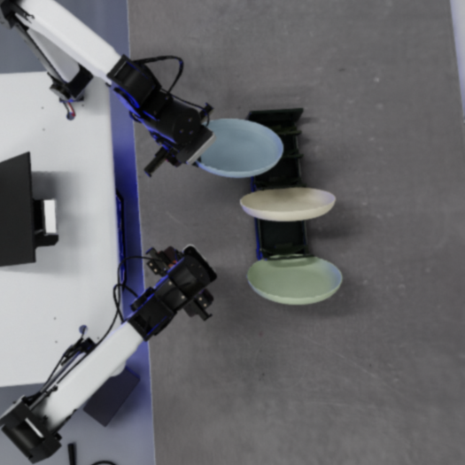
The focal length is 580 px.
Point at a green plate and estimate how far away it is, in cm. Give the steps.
Pixel: (264, 278)
Edges: (249, 282), (341, 279)
Size in the image = √((341 - 249)² + (282 - 279)²) = 92 px
Actual size ≈ 18.9 cm
Depth = focal length × actual size / size in the image = 580 × 18.9 / 92 = 119.2 cm
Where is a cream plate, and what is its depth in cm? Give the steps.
Pixel: (295, 199)
Edges: (241, 204), (333, 204)
Size in the image = 333 - 241 = 92 px
Actual size ≈ 19.6 cm
Depth = focal length × actual size / size in the image = 580 × 19.6 / 92 = 123.6 cm
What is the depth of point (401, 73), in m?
1.361
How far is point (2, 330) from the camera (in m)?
1.246
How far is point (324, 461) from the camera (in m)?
1.247
